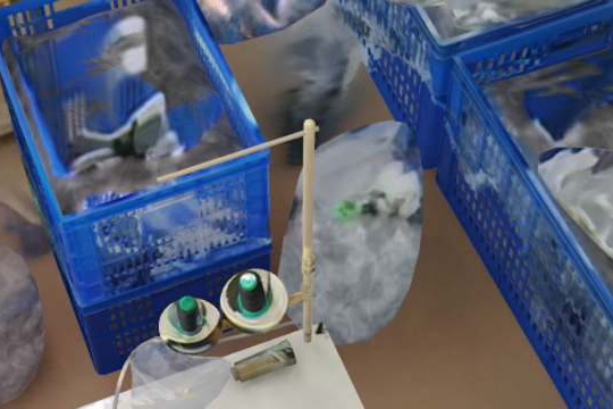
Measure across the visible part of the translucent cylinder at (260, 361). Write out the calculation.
Physical size: about 12.6 cm
Edges: (230, 372), (293, 351)
Size in the image = sqrt((293 - 230)^2 + (372 - 351)^2) = 66 px
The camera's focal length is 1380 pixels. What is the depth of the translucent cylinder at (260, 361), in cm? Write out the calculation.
Distance = focal length * physical size / size in the image = 1380 * 12.6 / 66 = 263.5 cm
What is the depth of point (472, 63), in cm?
342.7
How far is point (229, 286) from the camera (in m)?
2.499
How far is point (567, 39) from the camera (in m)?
3.514
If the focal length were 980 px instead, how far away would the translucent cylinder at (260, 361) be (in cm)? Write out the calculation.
Distance = focal length * physical size / size in the image = 980 * 12.6 / 66 = 187.1 cm
